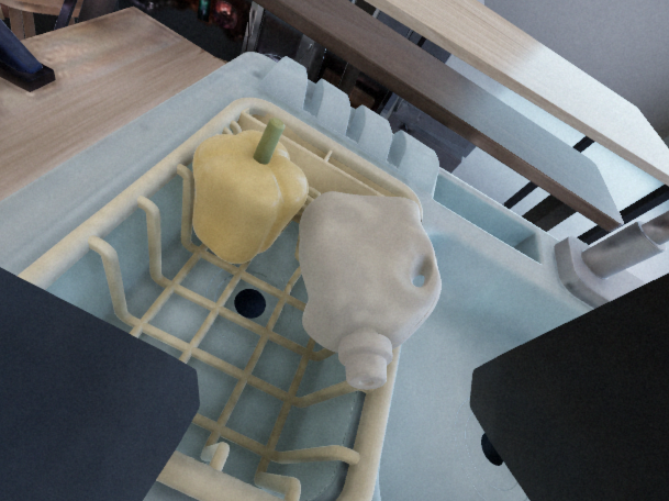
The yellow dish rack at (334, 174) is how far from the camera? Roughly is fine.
20 cm.
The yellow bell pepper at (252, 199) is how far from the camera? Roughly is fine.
14 cm.
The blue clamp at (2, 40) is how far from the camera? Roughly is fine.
22 cm.
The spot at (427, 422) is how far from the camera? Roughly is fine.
20 cm.
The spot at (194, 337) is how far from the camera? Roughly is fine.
17 cm.
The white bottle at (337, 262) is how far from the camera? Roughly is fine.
14 cm.
